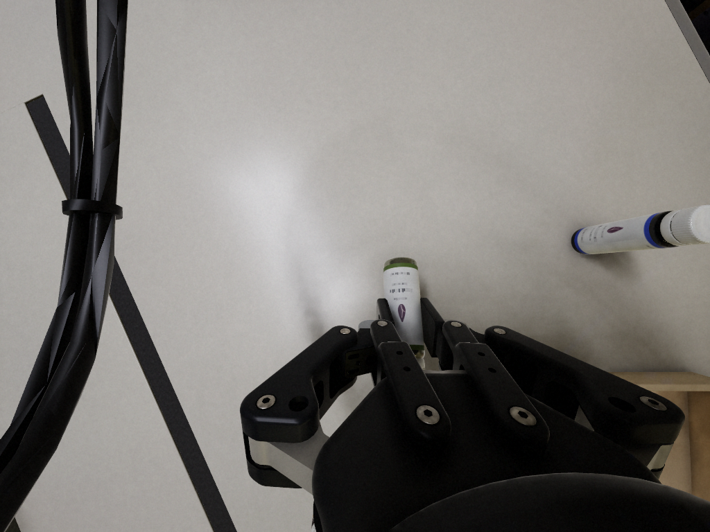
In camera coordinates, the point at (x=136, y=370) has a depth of 22 centimeters.
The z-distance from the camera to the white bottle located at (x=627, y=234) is 17 centimeters.
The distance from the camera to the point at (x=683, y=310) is 21 centimeters.
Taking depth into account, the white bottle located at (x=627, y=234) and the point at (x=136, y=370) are 41 centimeters apart.
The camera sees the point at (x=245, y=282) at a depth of 22 centimeters.
